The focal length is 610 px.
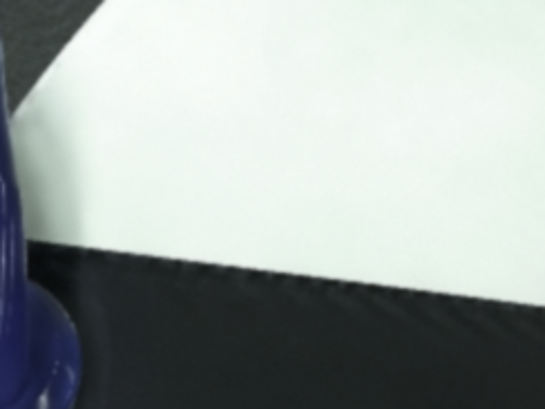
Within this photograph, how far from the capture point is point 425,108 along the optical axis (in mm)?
171

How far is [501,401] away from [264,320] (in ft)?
0.157

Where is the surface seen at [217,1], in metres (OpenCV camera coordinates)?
(-0.015, -0.051, 0.159)

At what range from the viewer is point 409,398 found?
0.387 ft

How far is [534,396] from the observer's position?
13.2cm

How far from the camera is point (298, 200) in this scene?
0.135 metres

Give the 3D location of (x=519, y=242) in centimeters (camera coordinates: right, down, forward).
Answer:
(5.2, 0.9, 15.8)

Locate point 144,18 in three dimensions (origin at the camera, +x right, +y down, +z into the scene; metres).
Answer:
(-0.031, -0.044, 0.144)

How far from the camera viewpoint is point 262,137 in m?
0.140

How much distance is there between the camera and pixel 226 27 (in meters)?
0.155

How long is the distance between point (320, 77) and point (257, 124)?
27mm

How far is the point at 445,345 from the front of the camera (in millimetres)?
129

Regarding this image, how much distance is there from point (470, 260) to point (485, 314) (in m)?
0.014

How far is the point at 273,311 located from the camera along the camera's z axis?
0.114 meters

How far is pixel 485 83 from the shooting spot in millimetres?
189
